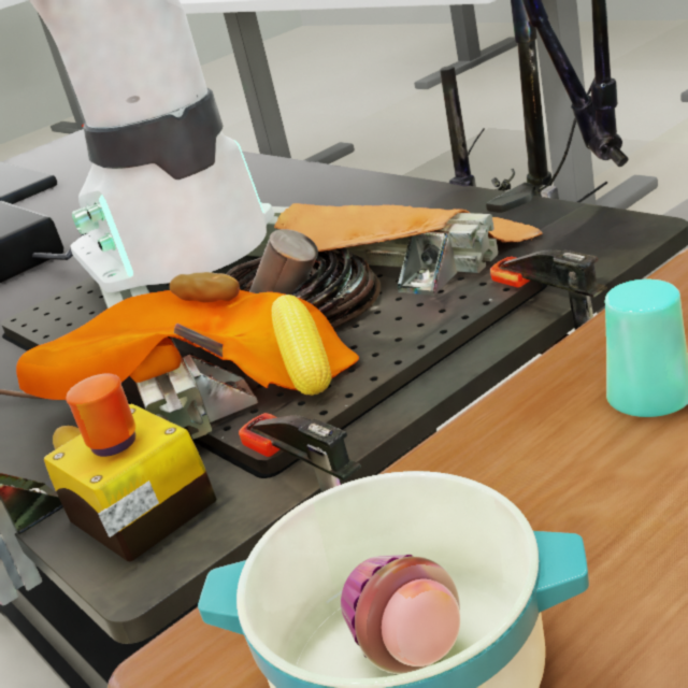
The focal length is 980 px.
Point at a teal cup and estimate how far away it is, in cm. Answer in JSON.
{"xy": [659, 387], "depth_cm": 54.3}
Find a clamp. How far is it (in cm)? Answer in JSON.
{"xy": [565, 262], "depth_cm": 74.7}
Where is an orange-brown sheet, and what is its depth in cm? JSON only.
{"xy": [360, 223], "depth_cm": 87.4}
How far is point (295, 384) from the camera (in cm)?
71.0
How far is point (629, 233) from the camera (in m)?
0.872
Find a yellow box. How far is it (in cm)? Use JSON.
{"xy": [156, 478], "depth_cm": 61.9}
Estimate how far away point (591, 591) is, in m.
0.447
